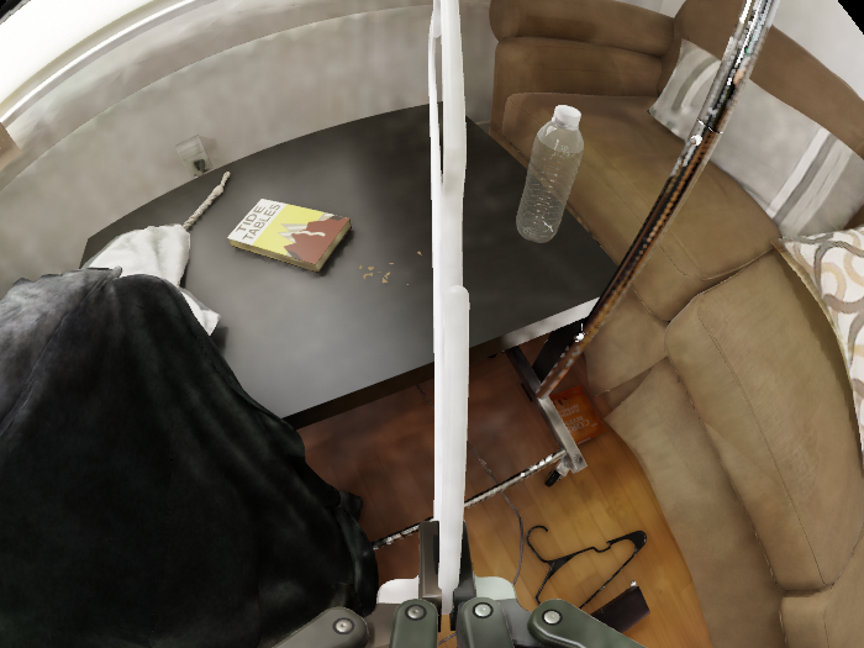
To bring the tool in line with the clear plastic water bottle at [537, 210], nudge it right.
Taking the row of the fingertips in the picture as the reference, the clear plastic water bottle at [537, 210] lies above it.
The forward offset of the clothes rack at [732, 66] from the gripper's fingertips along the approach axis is 9.0 centimeters.
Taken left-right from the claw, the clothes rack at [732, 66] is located 21.9 centimeters to the right.
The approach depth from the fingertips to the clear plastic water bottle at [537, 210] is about 36.6 centimeters.
